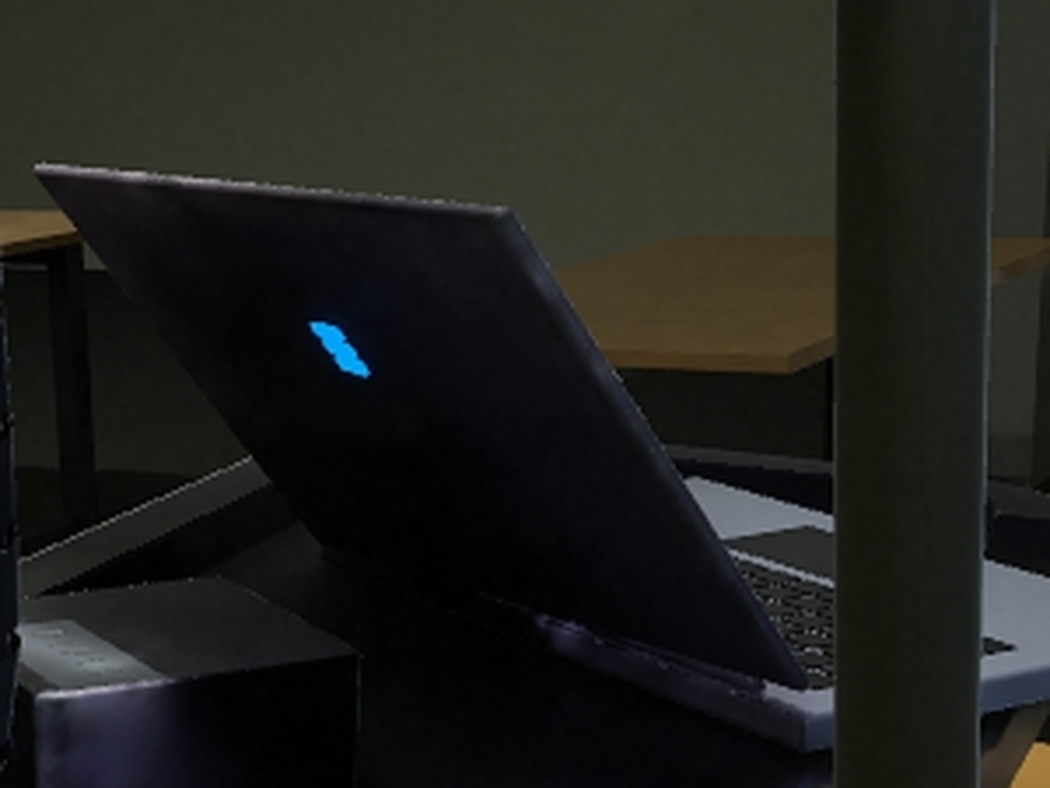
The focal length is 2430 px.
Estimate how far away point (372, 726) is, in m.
0.882
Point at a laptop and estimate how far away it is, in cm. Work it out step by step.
Position in the image: (505, 422)
Opposite edges: (202, 179), (802, 752)
Size in the image = √((802 - 202)² + (752 - 179)²) = 830 px
Physical size ≈ 29.2 cm
Distance = focal length × physical size / size in the image = 2430 × 29.2 / 830 = 85.5 cm
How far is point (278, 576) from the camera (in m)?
1.078
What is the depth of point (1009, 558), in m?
1.082
